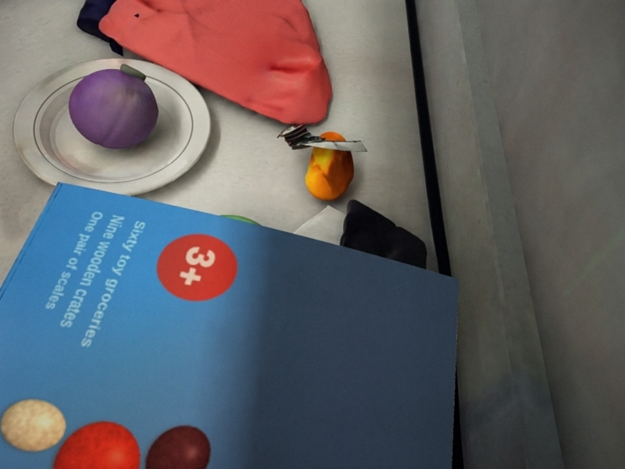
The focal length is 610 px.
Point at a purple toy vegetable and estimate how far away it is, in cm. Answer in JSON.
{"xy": [99, 115], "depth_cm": 46.2}
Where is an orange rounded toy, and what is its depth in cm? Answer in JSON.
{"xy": [334, 178], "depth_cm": 49.2}
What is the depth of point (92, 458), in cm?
20.9
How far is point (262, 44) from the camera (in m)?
0.57
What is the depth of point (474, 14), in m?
0.52
